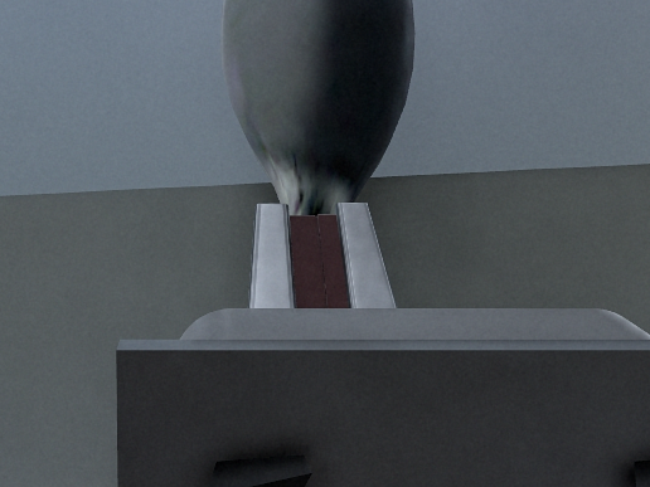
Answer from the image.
Suppose you drive the end effector forward by 3cm. Would you still come up short of pixel (338, 144)? (yes/no)
No.
What is the fingertip distance to pixel (305, 53)? Roughly is fine.
3cm.
